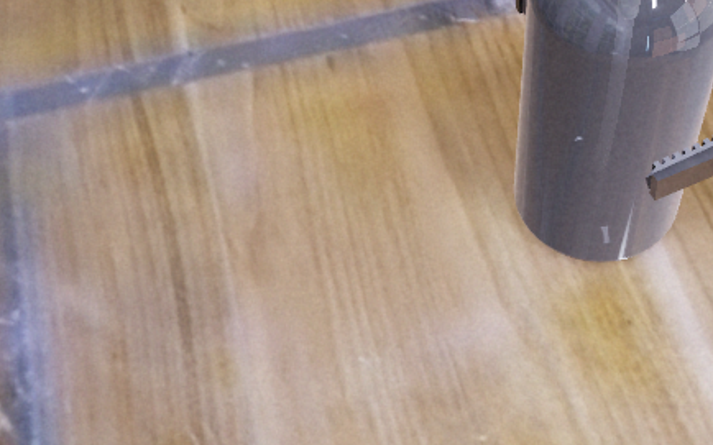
Tell me the distance from the camera to pixel (122, 66). In m, please. -> 0.556 m
Tell me the distance from the camera to pixel (206, 347). In m, please. -> 0.468 m
Tell me the distance from the camera to pixel (531, 243). In m, please. -> 0.484 m
Tell me the distance from the camera to pixel (130, 391). In m, please. -> 0.459 m
Tell me the distance from the camera to pixel (426, 35). In m, please. -> 0.554 m
Tell me the distance from the camera to pixel (86, 288). In m, please. -> 0.488 m
How far from the camera would you say pixel (128, 279) is? In m, please. -> 0.489 m
